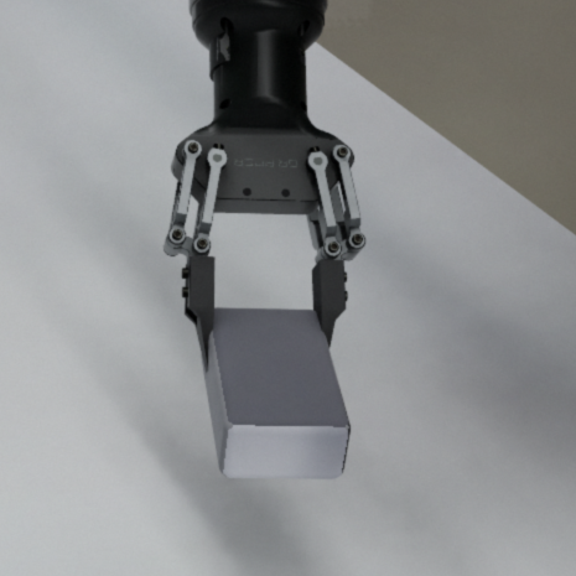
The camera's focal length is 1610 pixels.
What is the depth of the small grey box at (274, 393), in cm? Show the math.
Physical span ≈ 6.8 cm
Opposite edges: (207, 393), (341, 393)
Apparent span = 341 − 207 = 134 px
Depth = focal length × physical span ÷ apparent span = 1610 × 6.8 ÷ 134 = 81.7 cm
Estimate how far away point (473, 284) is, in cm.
106.2
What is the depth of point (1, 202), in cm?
111.6
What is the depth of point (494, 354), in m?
0.994
